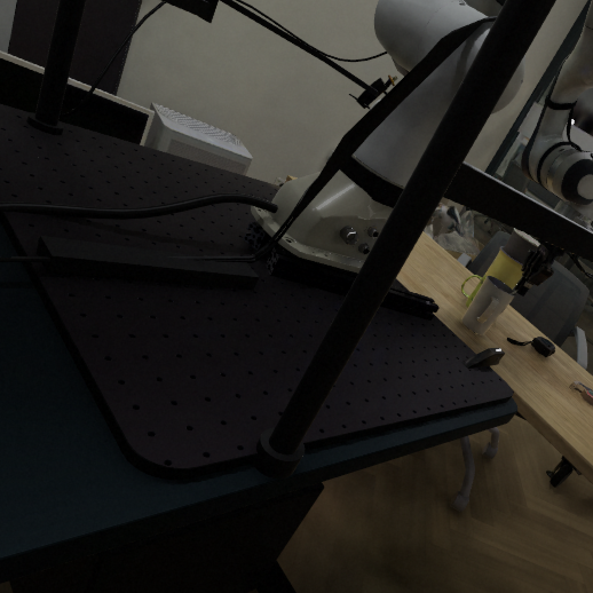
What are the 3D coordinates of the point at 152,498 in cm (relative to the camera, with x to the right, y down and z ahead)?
(-9.0, 14.8, 38.4)

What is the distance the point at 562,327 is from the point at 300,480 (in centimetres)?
165.4

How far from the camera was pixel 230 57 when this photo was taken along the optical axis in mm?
2349

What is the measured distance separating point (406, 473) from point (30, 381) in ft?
4.831

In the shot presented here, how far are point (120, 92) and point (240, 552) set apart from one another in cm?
187.2

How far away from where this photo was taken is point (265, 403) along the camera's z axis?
49.9 centimetres

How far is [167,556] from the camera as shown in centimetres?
78.6

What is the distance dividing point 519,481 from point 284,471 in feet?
6.026

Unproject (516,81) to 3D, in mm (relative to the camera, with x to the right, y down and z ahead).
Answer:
(302, -278, 643)

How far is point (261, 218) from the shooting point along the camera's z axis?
30.62 inches

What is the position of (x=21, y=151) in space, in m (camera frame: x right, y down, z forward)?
(-0.302, -0.162, 0.763)

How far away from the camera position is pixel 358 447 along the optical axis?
1.674ft

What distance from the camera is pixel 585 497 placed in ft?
6.380

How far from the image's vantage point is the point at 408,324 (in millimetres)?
808

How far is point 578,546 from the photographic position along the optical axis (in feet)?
5.350

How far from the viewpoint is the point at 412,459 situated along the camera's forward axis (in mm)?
1748
